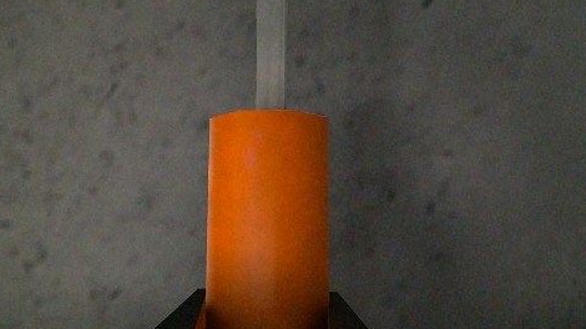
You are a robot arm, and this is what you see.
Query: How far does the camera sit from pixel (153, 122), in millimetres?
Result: 161
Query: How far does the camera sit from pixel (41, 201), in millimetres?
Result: 159
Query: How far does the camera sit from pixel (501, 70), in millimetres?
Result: 159
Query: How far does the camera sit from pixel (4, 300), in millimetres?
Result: 156
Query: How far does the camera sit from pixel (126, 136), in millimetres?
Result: 160
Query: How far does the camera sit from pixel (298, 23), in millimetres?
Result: 163
